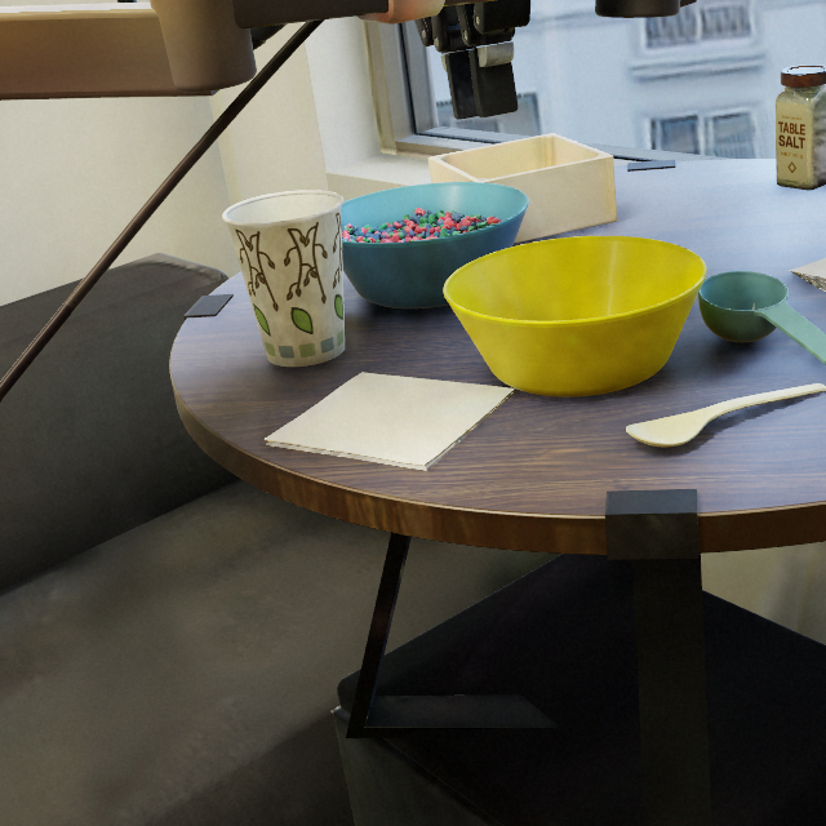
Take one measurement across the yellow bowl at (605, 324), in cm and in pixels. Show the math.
Actual size ≈ 14.5 cm
Edge pixels: (462, 324), (690, 308)
Apparent size = √((690 − 462)² + (324 − 308)²) = 229 px
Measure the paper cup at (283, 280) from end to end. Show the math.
Actual size ≈ 13.2 cm
Edge pixels: (283, 192), (283, 366)
Apparent size = 366 − 192 = 174 px
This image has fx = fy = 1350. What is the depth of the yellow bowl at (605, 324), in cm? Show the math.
Distance = focal length × actual size / apparent size = 1350 × 14.5 / 229 = 85.5 cm
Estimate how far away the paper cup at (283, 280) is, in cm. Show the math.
Distance = focal length × actual size / apparent size = 1350 × 13.2 / 174 = 102.4 cm
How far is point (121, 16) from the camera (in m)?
0.43
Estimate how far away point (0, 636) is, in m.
1.92
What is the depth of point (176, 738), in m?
1.66
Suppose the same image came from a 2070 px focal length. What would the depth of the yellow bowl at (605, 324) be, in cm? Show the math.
Distance = focal length × actual size / apparent size = 2070 × 14.5 / 229 = 131.1 cm
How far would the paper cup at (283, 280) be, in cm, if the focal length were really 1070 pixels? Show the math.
Distance = focal length × actual size / apparent size = 1070 × 13.2 / 174 = 81.2 cm
